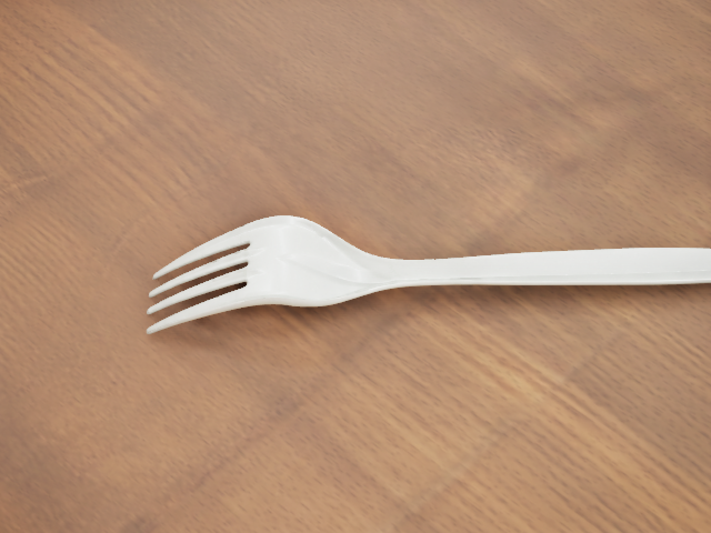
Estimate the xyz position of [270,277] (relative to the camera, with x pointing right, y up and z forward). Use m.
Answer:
(-0.022, -0.003, 0.417)

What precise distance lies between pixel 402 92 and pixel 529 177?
49 millimetres

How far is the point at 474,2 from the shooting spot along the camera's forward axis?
491mm

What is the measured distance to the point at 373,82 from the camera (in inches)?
18.77

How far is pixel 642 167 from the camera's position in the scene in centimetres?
44.5

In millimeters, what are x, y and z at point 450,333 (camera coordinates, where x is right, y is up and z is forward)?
(24, -17, 421)

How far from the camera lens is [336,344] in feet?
1.389

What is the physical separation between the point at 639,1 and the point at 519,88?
0.156 feet

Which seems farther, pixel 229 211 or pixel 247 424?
pixel 229 211

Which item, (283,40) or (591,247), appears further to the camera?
(283,40)

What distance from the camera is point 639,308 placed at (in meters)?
0.418

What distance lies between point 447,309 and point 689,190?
0.241 ft

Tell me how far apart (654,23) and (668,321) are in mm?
104

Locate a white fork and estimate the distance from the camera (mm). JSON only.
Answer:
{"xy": [306, 265], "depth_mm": 423}

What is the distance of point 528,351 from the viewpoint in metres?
0.415

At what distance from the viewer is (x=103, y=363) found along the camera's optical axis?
429mm

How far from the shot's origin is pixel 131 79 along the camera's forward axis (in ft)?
1.609

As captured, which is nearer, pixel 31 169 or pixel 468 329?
pixel 468 329
